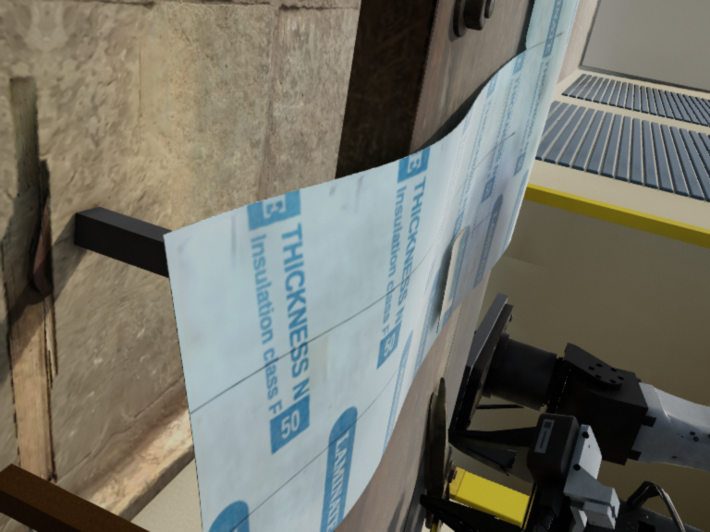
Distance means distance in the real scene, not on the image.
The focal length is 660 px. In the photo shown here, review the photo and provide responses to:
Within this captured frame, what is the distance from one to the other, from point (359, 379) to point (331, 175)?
148.7 centimetres

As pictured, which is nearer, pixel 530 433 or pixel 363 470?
pixel 363 470

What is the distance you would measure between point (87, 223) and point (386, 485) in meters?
0.589

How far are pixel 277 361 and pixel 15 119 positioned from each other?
2.077 ft

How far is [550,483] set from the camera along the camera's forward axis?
1.372ft

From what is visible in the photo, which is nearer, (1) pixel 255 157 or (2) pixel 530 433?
(2) pixel 530 433

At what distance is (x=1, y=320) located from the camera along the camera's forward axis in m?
0.745

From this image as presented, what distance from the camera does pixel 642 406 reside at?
58.7cm

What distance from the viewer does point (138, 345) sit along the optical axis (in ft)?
3.369

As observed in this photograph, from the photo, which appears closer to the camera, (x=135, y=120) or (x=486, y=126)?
(x=486, y=126)

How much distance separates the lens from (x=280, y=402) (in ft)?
0.585

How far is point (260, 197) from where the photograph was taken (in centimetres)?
129.0

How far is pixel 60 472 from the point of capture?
0.934 metres

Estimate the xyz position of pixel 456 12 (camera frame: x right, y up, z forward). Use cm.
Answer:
(2.9, 7.4, 19.1)

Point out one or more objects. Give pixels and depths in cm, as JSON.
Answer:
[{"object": "large metal scissors", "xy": [434, 467], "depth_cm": 48.8}]

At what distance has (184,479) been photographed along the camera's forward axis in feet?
3.595

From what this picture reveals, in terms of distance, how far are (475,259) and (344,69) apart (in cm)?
128.3

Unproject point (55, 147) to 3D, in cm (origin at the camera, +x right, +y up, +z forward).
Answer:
(-34.0, 13.5, 74.4)
